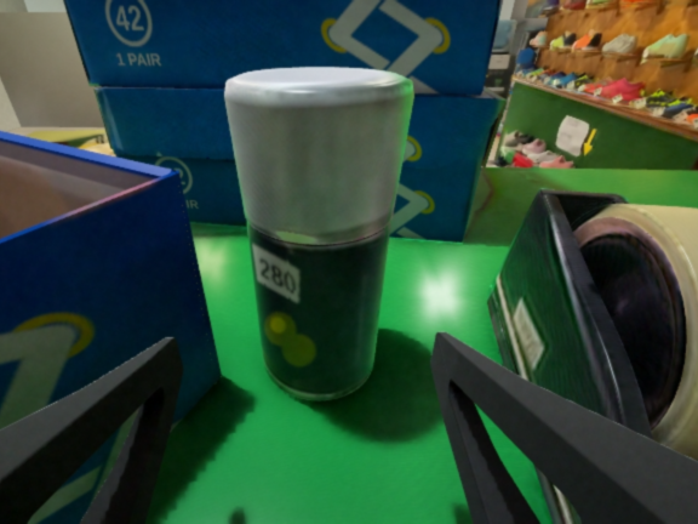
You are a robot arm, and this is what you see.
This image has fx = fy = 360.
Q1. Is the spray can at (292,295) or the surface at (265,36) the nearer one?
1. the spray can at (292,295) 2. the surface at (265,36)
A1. 1

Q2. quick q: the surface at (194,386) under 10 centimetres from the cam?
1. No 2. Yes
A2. 1

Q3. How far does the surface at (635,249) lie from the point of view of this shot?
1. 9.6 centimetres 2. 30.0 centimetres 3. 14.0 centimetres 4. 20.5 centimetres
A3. 3

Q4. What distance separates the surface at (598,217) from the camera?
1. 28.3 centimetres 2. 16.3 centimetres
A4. 2

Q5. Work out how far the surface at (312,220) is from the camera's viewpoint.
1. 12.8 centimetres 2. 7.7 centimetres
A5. 1

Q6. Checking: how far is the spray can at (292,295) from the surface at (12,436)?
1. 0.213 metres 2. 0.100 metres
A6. 2

